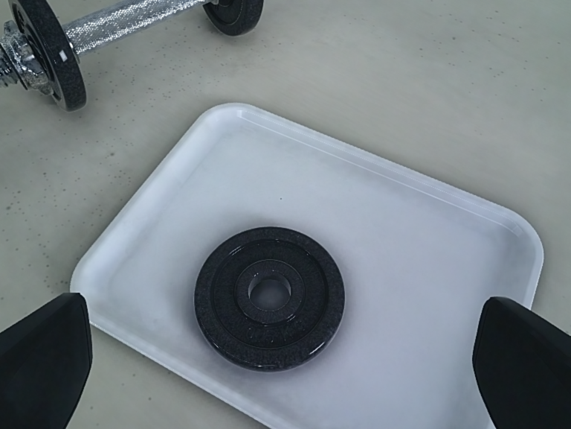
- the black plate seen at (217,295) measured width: 9.1 cm
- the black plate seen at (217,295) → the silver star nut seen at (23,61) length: 21.5 cm
